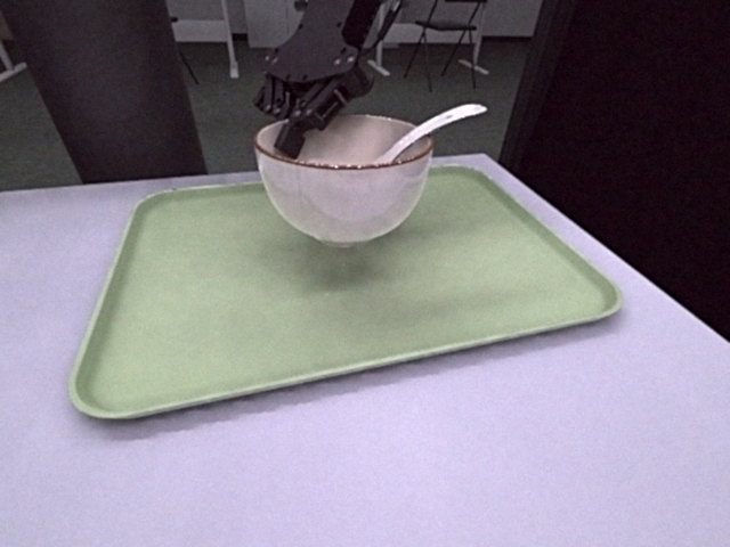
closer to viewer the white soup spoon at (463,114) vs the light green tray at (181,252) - The white soup spoon
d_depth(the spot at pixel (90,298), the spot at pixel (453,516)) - 0.105m
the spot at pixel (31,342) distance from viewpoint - 0.251m
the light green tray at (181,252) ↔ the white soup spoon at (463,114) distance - 0.250m
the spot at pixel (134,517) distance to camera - 0.175m
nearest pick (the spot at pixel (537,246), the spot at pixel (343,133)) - The spot at pixel (343,133)
